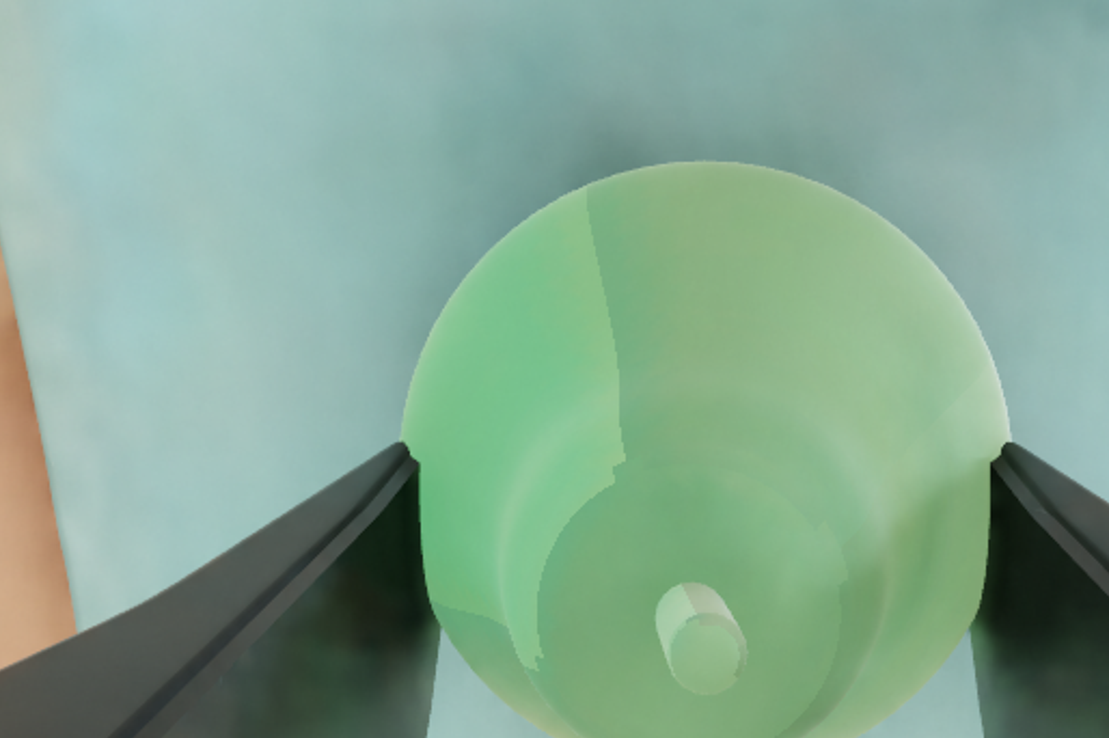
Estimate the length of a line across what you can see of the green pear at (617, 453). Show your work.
Physical size ~ 3.7 cm
Endpoints: (403, 412), (989, 524)
Size in pixels = sqrt((989 - 403)**2 + (524 - 412)**2) = 597 px
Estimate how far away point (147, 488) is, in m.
0.142
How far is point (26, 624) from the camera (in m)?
0.151
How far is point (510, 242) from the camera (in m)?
0.111
